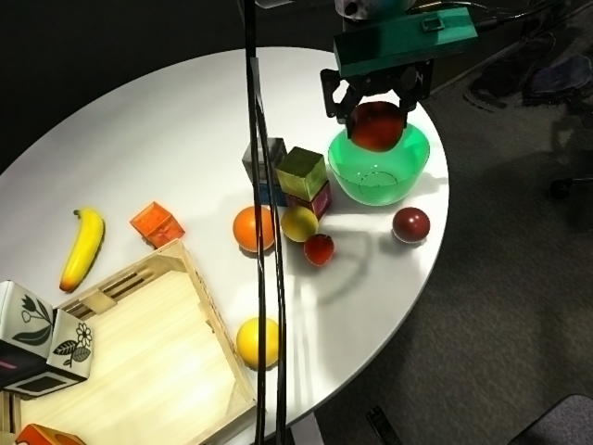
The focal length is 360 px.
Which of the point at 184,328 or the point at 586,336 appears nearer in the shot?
the point at 184,328

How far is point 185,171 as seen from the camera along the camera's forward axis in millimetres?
740

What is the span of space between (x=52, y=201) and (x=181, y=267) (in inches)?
16.16

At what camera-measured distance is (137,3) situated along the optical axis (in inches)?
40.52

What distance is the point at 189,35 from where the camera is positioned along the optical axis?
1.150 meters

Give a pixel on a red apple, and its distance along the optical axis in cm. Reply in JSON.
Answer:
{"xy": [374, 128], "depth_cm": 50.0}

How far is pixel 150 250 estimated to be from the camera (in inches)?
24.73

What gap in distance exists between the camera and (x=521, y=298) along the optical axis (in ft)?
3.886

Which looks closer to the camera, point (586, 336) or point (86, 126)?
point (86, 126)

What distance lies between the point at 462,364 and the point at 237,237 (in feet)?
2.988

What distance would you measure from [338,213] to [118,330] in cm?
38.3

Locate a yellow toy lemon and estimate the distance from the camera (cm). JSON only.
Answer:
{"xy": [295, 219], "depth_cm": 54.1}

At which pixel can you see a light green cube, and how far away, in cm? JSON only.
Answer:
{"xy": [303, 174], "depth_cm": 52.2}

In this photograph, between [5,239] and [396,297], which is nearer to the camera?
[396,297]

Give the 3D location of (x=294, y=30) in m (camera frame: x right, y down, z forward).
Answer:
(-0.008, -0.685, 1.286)

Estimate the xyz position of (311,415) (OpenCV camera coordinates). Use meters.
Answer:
(0.046, 0.575, 1.075)

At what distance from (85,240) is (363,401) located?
89.2cm

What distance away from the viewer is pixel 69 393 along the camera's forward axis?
0.493 metres

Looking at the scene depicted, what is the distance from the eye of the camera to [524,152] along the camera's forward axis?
1.562 m

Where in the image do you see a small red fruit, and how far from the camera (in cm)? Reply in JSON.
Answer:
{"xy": [313, 245], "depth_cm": 51.8}

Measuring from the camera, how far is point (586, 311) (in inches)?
44.16
